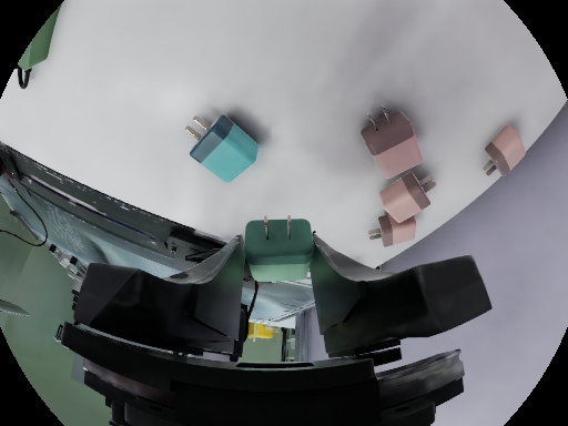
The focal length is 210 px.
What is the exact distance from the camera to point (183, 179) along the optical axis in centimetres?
21.3

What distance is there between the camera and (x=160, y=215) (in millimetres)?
266

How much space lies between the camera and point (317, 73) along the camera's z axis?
5.07 inches

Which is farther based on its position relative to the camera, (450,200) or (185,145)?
(450,200)

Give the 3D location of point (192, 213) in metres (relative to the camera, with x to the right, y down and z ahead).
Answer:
(-0.120, 0.001, 0.258)

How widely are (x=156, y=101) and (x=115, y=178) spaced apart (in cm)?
13.8

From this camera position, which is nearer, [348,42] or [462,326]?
[348,42]

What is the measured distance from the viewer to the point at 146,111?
14.9 centimetres

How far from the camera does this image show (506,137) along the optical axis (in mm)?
119

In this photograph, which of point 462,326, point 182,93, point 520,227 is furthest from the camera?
point 462,326

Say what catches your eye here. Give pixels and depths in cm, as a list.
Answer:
- green plug block (269, 245): 11.9 cm
- pink plug block (509, 148): 11.7 cm
- blue plug block (227, 163): 16.4 cm

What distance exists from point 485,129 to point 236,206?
29.7 centimetres

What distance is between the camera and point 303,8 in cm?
9.1

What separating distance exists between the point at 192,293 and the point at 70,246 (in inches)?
29.70

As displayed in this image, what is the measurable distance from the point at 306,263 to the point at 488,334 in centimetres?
31.9

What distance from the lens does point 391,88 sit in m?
0.130

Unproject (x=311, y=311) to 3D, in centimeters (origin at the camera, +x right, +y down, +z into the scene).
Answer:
(8.5, 30.6, 60.5)

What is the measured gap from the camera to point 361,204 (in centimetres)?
23.2
